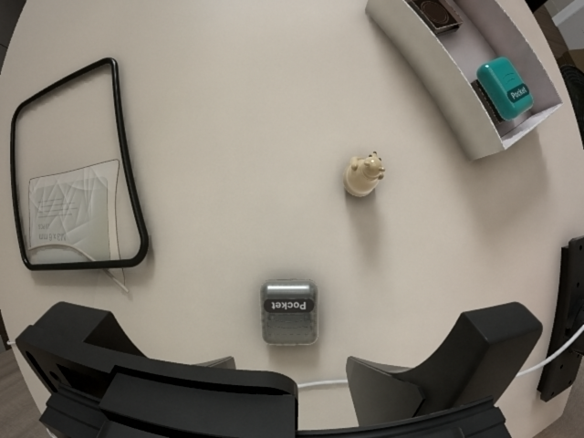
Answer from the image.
What's the z-distance of the beige bear figurine @ (x=369, y=176) from the camera?
About 6.1 in
farther from camera: the spot at (x=107, y=199) or the spot at (x=270, y=397)?
The spot at (x=107, y=199)
I'd like the distance from the camera to the teal case @ (x=513, y=99).
About 5.8 in
how far is it the teal case @ (x=513, y=99) to the beige bear figurine @ (x=369, y=176)
About 5.6 in
From the camera's point of view, is the grey case @ (x=289, y=297) more than 9 in away? (yes/no)
No
From the grey case @ (x=289, y=297), how far is the spot at (x=563, y=356)?
About 12.7 in
